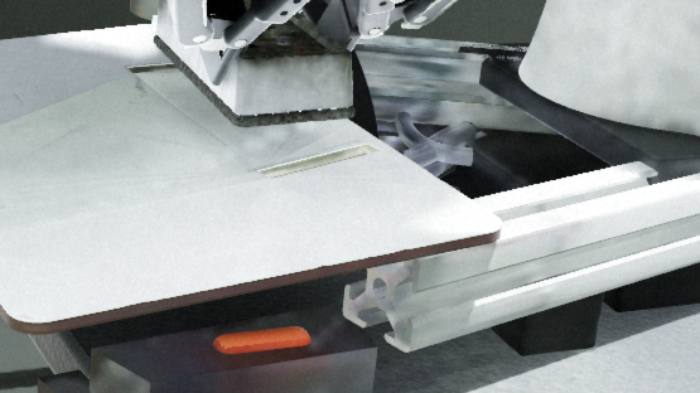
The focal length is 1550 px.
From where the picture was taken, the surface at 448,296 is about 62.0 cm away.
Taking depth into account, the surface at 459,130 and the surface at 573,124 are 8.8 cm apart.
The range from the camera to the surface at 573,124 is 77.4 cm.
From the viewpoint of this photo, the surface at 599,10 is 76.7 cm away.
Measured from the camera, the surface at 571,166 sits behind the surface at 628,266 by 15.0 cm.
The surface at 597,32 and the surface at 448,296 are 21.0 cm apart.
The direct distance between the surface at 599,10 and the surface at 571,166 works out to 9.9 cm.
